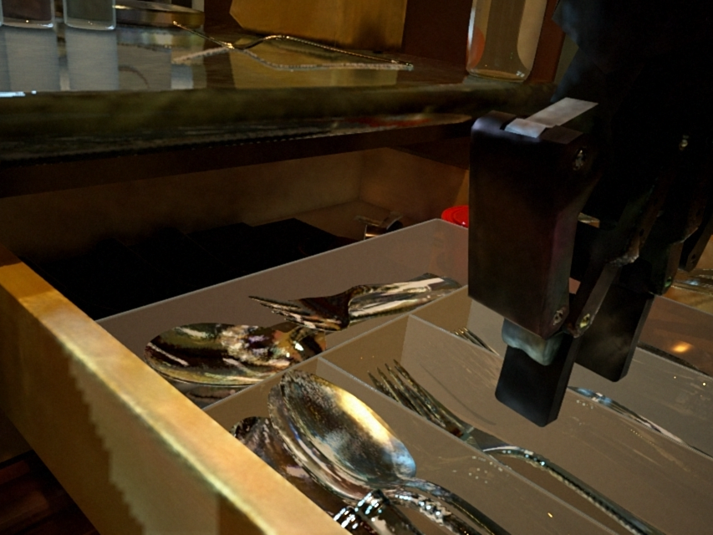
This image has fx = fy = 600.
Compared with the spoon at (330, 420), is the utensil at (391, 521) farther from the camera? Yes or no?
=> No.
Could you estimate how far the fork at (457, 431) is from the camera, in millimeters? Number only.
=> 286
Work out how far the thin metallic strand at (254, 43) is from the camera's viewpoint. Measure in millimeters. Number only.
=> 505
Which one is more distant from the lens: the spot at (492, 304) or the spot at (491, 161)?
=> spot at (492, 304)
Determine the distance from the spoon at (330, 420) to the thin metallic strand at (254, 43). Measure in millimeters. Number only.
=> 365
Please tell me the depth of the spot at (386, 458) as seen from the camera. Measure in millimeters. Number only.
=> 246
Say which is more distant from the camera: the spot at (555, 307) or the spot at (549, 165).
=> spot at (555, 307)
